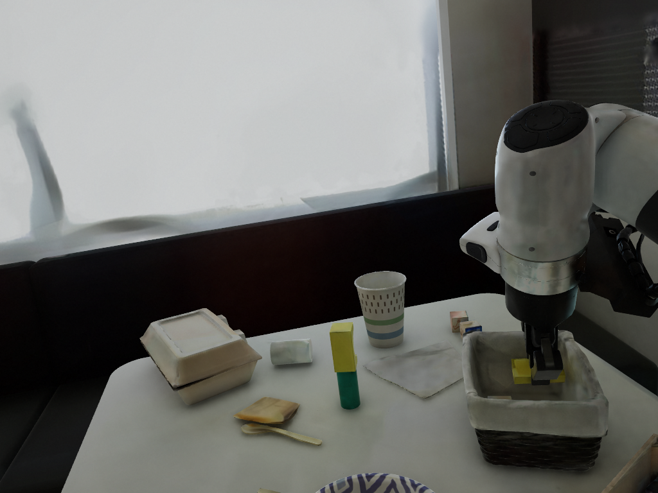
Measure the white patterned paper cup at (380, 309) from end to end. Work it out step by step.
Actual span: about 13.5 cm
Opposite edges: (380, 271), (380, 348)
Span in the image = 348 - 271 = 77 px
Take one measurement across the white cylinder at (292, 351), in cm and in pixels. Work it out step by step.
Actual span: about 7.2 cm
Opposite edges: (269, 353), (312, 350)
Span in the image = sqrt((312 - 269)^2 + (353 - 350)^2) = 43 px
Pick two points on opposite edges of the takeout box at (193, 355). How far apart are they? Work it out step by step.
Actual span: about 12.8 cm
Opposite edges: (163, 376), (233, 330)
Span in the image = sqrt((233 - 163)^2 + (376 - 330)^2) = 84 px
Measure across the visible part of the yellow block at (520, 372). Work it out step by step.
Actual span: about 3.2 cm
Opposite edges: (520, 358), (521, 383)
Span in the image = sqrt((521 - 520)^2 + (383 - 358)^2) = 25 px
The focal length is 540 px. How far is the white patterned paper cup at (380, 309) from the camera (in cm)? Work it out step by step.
Depth = focal length * actual span / span in the image = 540 * 13.5 / 77 = 94.7 cm
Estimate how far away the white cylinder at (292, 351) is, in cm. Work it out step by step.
Depth = focal length * actual span / span in the image = 540 * 7.2 / 43 = 90.4 cm
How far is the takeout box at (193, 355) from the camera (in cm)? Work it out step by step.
Depth = focal length * actual span / span in the image = 540 * 12.8 / 84 = 82.3 cm
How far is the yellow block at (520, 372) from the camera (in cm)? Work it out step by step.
Depth = focal length * actual span / span in the image = 540 * 3.2 / 25 = 69.1 cm
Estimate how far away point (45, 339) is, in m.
1.500
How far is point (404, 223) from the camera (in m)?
1.580
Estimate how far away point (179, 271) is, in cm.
151.3
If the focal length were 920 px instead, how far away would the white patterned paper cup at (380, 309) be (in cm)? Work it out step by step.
Depth = focal length * actual span / span in the image = 920 * 13.5 / 77 = 161.3 cm
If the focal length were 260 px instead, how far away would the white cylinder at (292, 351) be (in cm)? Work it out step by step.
Depth = focal length * actual span / span in the image = 260 * 7.2 / 43 = 43.5 cm
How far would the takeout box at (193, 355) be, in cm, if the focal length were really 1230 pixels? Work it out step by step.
Depth = focal length * actual span / span in the image = 1230 * 12.8 / 84 = 187.4 cm
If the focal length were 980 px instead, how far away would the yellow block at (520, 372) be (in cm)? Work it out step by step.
Depth = focal length * actual span / span in the image = 980 * 3.2 / 25 = 125.4 cm
